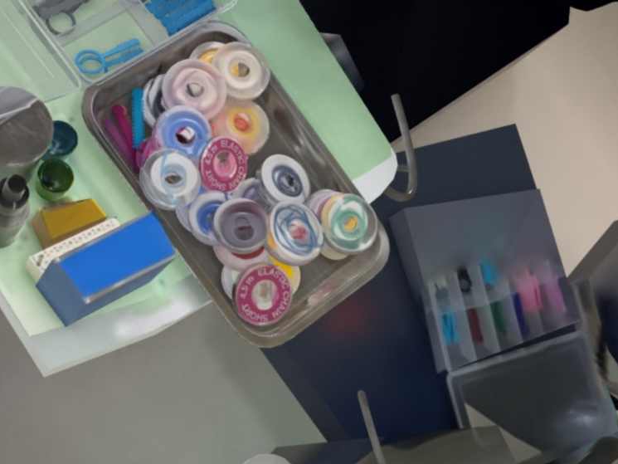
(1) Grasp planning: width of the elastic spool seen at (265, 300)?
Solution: Approx. 57 mm.
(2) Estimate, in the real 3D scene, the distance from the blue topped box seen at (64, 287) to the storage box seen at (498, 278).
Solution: Approx. 892 mm.
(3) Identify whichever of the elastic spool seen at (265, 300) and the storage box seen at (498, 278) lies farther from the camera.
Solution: The storage box.
